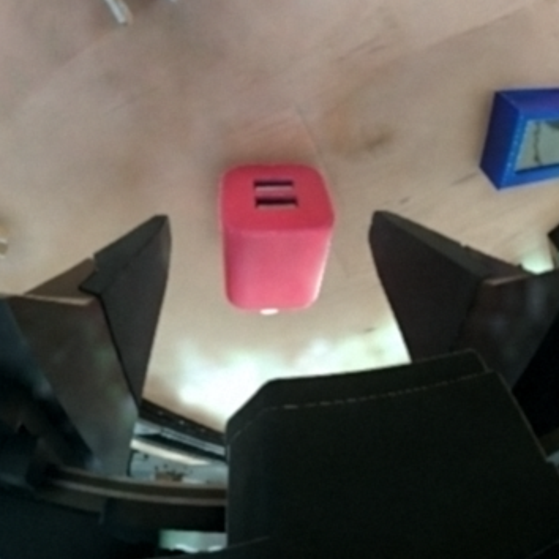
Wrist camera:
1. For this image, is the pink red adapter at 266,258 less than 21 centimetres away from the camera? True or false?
true
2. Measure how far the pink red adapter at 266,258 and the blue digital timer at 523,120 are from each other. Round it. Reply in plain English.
Looks like 10 centimetres.
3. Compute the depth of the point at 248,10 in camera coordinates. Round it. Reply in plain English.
8 centimetres, roughly.
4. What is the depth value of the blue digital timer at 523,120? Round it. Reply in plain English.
About 9 centimetres from the camera.
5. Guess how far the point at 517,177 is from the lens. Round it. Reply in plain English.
Close to 11 centimetres.
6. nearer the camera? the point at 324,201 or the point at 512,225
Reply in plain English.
Pretty sure it's the point at 324,201.
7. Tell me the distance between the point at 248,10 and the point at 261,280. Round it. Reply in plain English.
It comes to 8 centimetres.
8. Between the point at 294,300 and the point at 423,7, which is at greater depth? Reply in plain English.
The point at 294,300 sits farther back.
